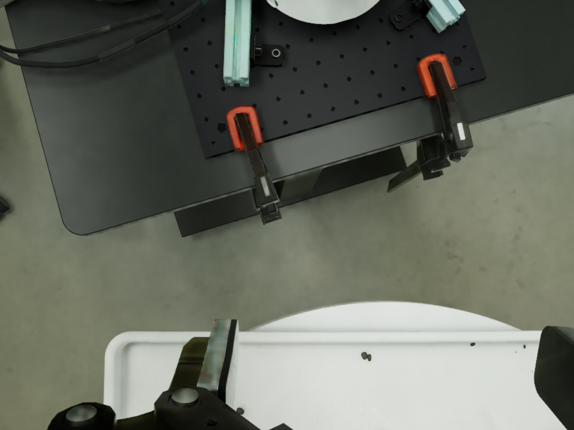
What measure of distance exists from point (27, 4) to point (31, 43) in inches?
1.67

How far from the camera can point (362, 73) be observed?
558mm

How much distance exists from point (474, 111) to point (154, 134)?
33.4cm

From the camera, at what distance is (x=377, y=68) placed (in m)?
0.560

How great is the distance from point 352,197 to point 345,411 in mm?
832

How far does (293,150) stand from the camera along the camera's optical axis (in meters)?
0.557

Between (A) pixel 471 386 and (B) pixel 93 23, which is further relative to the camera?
(A) pixel 471 386

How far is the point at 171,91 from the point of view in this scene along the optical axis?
55.8 cm

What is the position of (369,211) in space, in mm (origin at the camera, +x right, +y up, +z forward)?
(223, 10, 1463)

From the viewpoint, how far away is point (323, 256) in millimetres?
1446

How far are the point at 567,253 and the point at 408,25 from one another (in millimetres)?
1159

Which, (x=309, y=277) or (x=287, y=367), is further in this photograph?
(x=309, y=277)

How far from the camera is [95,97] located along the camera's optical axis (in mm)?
554

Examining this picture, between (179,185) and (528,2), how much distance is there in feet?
1.375

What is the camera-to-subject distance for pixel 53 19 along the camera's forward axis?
55.9 cm

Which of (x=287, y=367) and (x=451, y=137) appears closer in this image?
(x=451, y=137)

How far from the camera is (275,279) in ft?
4.707

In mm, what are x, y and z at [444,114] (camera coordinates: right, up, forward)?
(157, 101, 543)

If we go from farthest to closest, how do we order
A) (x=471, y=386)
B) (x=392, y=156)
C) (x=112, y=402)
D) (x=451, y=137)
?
(x=392, y=156) > (x=471, y=386) > (x=112, y=402) > (x=451, y=137)

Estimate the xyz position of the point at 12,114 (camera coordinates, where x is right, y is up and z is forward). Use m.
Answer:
(-0.738, 0.270, 1.445)

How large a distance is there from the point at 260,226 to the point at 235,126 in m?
0.920

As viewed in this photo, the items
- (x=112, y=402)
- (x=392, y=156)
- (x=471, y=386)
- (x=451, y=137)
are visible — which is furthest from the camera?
(x=392, y=156)

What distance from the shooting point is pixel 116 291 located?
1.413 meters
